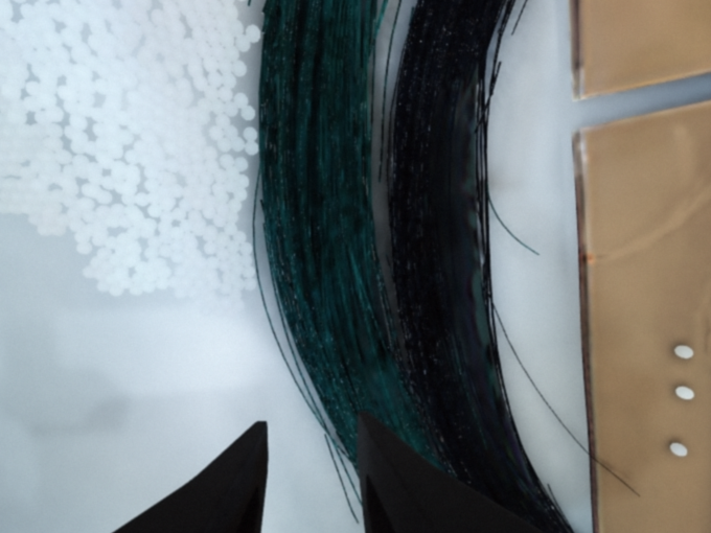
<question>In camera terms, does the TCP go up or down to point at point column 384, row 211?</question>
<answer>up</answer>
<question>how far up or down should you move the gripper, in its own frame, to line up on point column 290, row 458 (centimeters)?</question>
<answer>down by 7.2</answer>
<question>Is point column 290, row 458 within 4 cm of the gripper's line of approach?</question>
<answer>No</answer>
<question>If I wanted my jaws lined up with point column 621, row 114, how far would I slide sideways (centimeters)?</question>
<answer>right by 13.1</answer>
